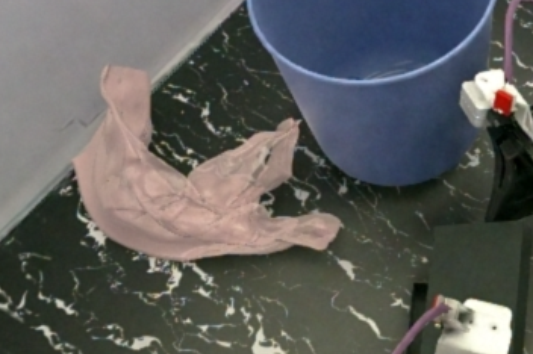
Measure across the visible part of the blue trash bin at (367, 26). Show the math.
Actual size: about 23.9 cm
Opposite edges: (249, 19), (490, 50)
Size in pixels = sqrt((490 - 249)^2 + (50 - 19)^2) = 243 px
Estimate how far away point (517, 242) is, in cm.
112.0
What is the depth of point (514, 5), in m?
1.05
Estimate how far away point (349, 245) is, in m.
1.28
